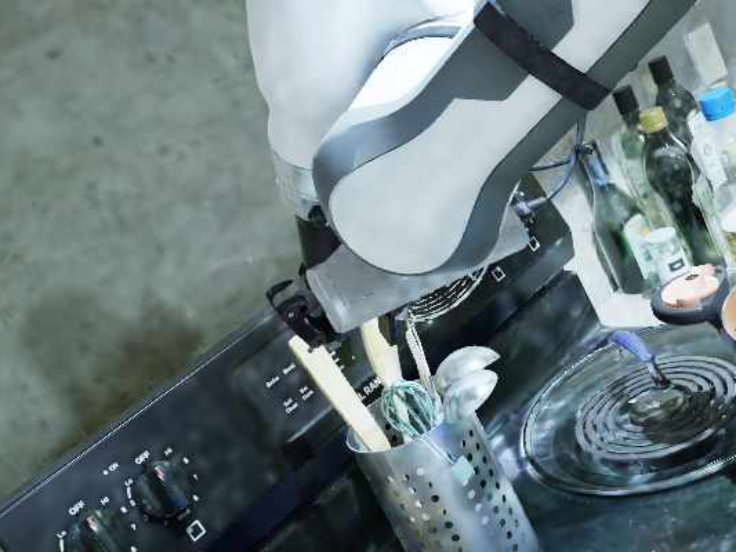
Q1. Which is farther away in this picture, the spot at <686, 109> or the steel ladle at <477, 393>? Reply in plain English.
A1. I think the spot at <686, 109>.

Q2. Straight-line distance, the wooden utensil at <354, 410> to the steel ladle at <477, 393>? Use centimetres. Reply in plain English.
A2. Somewhere around 13.2 cm.

Q3. Find the depth of the wooden utensil at <354, 410>. Use centimetres. Reply in plain English.
A3. Roughly 87.1 cm.

Q4. What's the straight distance from the spot at <707, 496> over to the spot at <133, 195>? Use centimetres. Reply in plain English.
A4. Approximately 64.2 cm.

Q5. Is the spot at <329, 44> nearer the camera than the spot at <616, 522>, or is it the reverse? Reply in plain English.
A5. Pretty sure it's the spot at <329, 44>.

Q6. Give me the range from the camera to the spot at <707, 496>. Use centimetres. Reply in plain English.
A6. Approximately 86.8 cm.

Q7. what depth is the spot at <282, 257> at
Use centimetres. Reply in plain English.
A7. Estimated at 110.4 cm.

